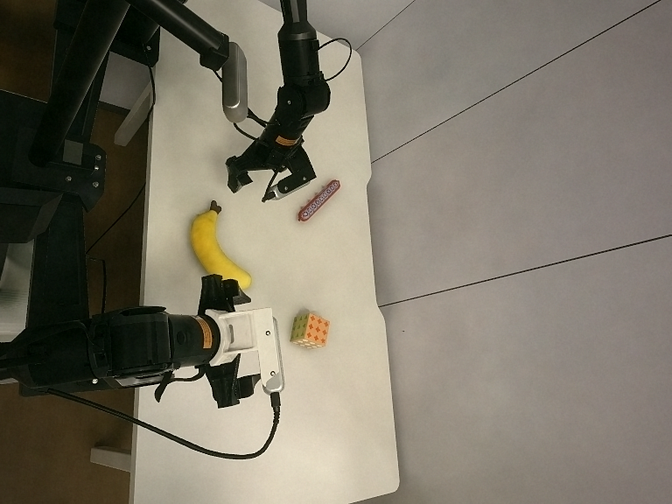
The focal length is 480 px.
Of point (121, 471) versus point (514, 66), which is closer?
point (514, 66)

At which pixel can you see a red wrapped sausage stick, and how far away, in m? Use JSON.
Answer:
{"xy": [307, 209], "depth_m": 1.112}

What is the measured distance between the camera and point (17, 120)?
0.77 meters

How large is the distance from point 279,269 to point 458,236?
1.336 ft

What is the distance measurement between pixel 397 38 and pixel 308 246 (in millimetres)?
650

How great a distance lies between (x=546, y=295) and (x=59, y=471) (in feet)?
4.41

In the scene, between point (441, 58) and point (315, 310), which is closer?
point (315, 310)

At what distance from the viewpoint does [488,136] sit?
1.05 m

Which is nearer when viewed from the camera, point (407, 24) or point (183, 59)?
point (183, 59)

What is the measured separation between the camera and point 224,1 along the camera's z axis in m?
1.15

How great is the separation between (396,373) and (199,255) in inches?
22.16

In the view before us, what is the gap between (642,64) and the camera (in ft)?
2.70

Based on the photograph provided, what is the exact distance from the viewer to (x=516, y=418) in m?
0.92

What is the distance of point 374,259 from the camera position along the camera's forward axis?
128.4 cm

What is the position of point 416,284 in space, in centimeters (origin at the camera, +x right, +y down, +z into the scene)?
(19.3, 7.9, 115.8)

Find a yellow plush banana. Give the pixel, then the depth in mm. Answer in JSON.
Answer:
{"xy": [222, 265], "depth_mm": 915}

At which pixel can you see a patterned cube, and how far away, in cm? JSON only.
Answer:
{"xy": [306, 334], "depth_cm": 98.3}

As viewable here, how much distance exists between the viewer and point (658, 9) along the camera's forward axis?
81.4cm

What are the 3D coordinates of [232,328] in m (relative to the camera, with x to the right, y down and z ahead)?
(-0.124, 0.092, 0.573)

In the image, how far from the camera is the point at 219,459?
2.827 ft
